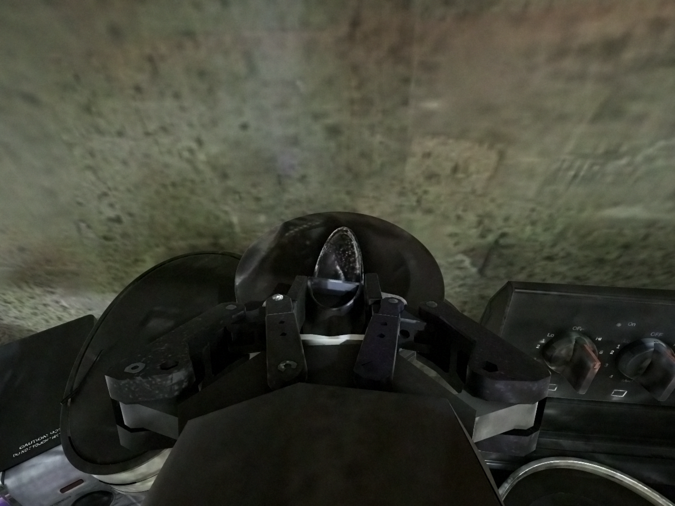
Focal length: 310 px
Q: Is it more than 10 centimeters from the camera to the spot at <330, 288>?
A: Yes.
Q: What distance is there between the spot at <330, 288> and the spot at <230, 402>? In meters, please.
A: 0.106
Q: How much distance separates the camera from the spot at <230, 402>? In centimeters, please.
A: 8.8
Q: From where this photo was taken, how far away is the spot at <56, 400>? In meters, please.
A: 0.352
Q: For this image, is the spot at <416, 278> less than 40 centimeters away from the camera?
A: Yes.
